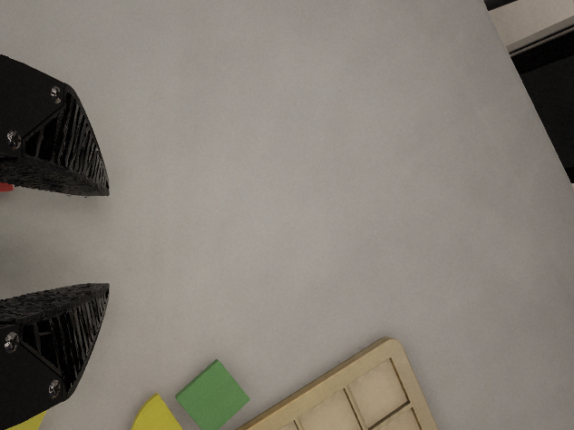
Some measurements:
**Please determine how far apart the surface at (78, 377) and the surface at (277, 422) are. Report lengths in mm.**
118 mm

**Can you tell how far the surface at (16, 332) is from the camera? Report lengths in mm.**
128 mm

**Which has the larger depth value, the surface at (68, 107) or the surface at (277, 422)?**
The surface at (277, 422)

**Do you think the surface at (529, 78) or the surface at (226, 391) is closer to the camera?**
The surface at (226, 391)

